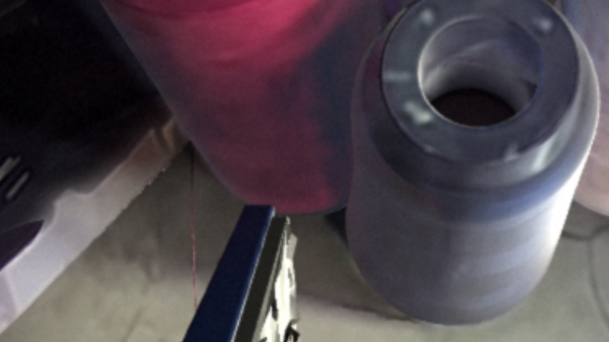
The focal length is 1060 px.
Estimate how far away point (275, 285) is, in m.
0.122
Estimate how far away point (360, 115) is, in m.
0.156
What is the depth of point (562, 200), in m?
0.172
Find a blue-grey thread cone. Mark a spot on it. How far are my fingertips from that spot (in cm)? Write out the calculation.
Where the fingertips would meet: pixel (477, 297), depth ≈ 13.9 cm
Blue-grey thread cone: pixel (483, 211), depth ≈ 15.5 cm
Ahead = object depth - fingertip depth = 15.5 - 13.9 = 1.6 cm
Right of the fingertips ≈ 0.1 cm
Down from the fingertips ≈ -0.9 cm
Total distance = √(ahead² + right² + down²) = √(1.6² + 0.1² + (-0.9)²) = 1.8 cm
